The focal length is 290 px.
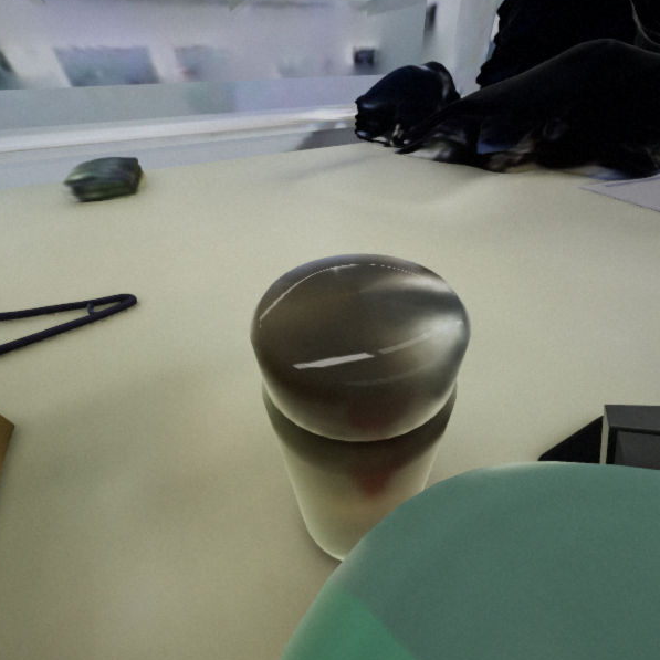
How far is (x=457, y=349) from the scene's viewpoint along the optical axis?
0.07 meters

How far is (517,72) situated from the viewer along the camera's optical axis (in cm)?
94.2

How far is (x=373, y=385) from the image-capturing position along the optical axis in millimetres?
67

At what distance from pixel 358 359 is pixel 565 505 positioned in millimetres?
49

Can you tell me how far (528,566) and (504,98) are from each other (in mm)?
1050

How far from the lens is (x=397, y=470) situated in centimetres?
9.0

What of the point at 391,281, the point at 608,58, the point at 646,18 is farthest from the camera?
the point at 646,18

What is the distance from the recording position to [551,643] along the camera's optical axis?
1.7 cm

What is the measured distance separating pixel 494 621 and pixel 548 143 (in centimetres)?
103.8

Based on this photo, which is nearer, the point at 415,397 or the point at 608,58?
the point at 415,397

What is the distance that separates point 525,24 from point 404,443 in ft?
4.33

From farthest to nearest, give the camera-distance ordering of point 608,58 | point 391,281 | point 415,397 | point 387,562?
1. point 608,58
2. point 391,281
3. point 415,397
4. point 387,562

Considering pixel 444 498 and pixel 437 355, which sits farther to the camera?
pixel 437 355

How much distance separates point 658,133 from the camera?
0.69 m

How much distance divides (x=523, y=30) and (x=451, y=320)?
129.8 cm

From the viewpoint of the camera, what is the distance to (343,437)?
0.08 m

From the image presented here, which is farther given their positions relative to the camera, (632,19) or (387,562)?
(632,19)

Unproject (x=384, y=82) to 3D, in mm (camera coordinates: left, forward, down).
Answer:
(-225, 1184, -969)

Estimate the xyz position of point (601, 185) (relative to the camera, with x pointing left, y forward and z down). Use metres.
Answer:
(-0.639, 0.665, -0.332)

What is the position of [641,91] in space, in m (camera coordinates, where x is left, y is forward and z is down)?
(-0.708, 0.647, -0.533)

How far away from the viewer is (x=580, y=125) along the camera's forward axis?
0.72 meters

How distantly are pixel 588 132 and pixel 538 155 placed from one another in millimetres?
103

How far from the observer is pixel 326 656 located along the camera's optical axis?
2.1cm
